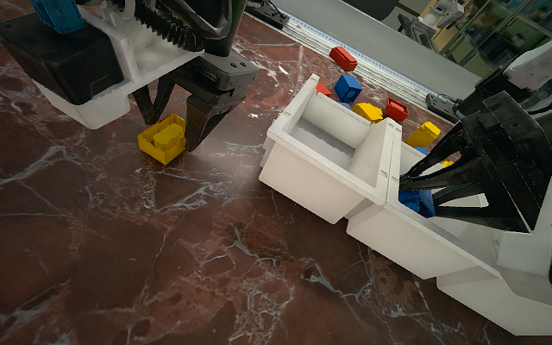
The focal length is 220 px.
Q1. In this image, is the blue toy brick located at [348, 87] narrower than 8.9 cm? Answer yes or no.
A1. Yes.

